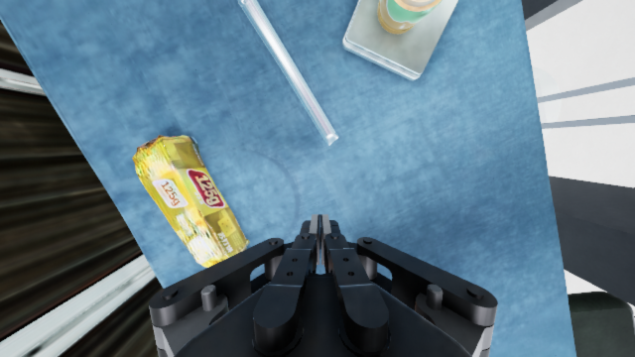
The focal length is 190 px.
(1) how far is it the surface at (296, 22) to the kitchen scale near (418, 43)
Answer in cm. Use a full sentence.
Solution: The real-world distance between the surface at (296, 22) and the kitchen scale near (418, 43) is approximately 14.6 cm.
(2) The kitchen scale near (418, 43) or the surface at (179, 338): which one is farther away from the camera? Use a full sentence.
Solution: Between the kitchen scale near (418, 43) and the surface at (179, 338), the one lying at greater depth is the kitchen scale near (418, 43).
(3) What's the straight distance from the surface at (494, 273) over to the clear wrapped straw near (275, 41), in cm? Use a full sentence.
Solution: The segment joining the surface at (494, 273) and the clear wrapped straw near (275, 41) has a length of 44.8 cm.
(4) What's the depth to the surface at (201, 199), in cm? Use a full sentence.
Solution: The surface at (201, 199) sits 23.2 cm from the camera.
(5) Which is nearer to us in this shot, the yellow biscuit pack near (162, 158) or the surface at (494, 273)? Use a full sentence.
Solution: Looking at the yellow biscuit pack near (162, 158) and the surface at (494, 273), what sits nearer the lens is the yellow biscuit pack near (162, 158).
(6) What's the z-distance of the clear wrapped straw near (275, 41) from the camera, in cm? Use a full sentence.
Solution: Along the camera's viewing axis, the clear wrapped straw near (275, 41) is 22.2 cm out.
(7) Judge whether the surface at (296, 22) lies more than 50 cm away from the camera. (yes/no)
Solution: No.
